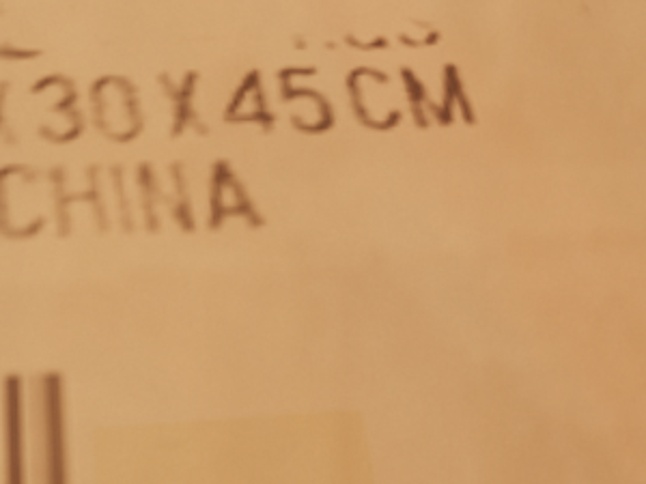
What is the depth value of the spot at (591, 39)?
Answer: ~13.5 inches
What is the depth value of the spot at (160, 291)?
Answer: ~10.9 inches
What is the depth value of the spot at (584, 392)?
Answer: ~10.9 inches
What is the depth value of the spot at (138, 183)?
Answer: ~11.5 inches
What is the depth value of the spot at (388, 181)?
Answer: ~11.9 inches
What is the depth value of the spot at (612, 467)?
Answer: ~10.5 inches
